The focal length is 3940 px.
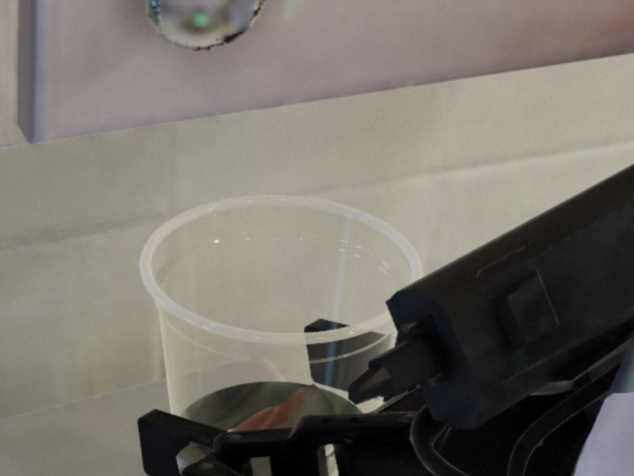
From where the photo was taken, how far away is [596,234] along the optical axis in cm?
114.8

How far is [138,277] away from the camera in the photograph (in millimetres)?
1506

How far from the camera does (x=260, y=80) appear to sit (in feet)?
3.554

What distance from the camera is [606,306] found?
1.146m

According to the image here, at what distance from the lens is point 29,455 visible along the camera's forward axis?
1405 millimetres

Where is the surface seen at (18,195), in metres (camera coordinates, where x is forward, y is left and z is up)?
(1.465, 0.111, 0.016)

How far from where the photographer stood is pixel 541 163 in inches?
60.79

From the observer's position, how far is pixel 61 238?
1.483m

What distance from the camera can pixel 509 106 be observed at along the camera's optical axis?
4.995ft

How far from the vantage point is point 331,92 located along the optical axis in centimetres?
109.5

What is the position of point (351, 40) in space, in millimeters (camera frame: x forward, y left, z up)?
(1087, -9, 54)

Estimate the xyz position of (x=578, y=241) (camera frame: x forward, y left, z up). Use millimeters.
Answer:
(1143, -76, -1)
